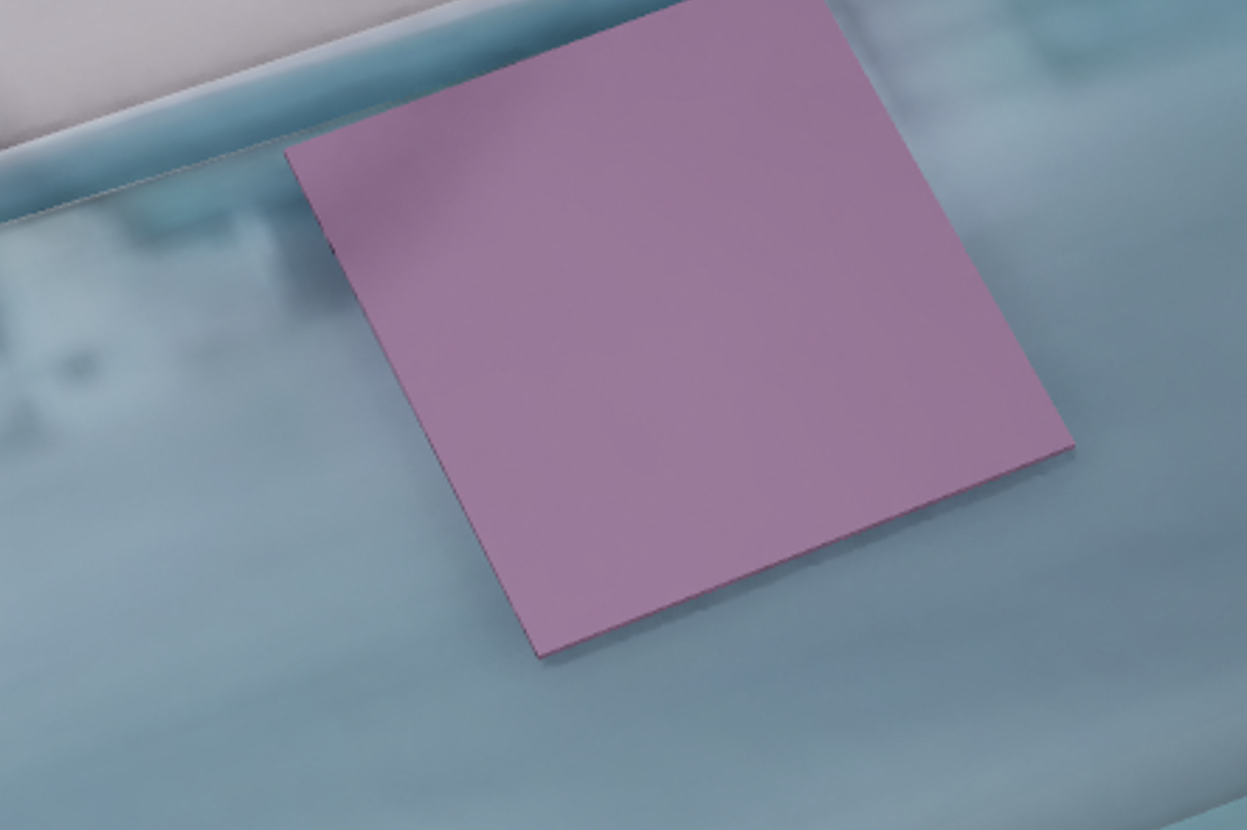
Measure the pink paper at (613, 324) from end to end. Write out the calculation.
Real size ≈ 6.0 cm
Edges: (411, 404), (936, 197)
Size in the image = √((936 - 411)² + (404 - 197)²) = 564 px
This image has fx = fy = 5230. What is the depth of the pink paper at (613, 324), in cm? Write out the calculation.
Distance = focal length × real size / size in the image = 5230 × 6.0 / 564 = 55.6 cm
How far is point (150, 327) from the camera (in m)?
0.539
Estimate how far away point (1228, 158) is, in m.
0.551
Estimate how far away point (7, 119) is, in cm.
59.9
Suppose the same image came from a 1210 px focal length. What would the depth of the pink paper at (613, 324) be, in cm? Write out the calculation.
Distance = focal length × real size / size in the image = 1210 × 6.0 / 564 = 12.9 cm
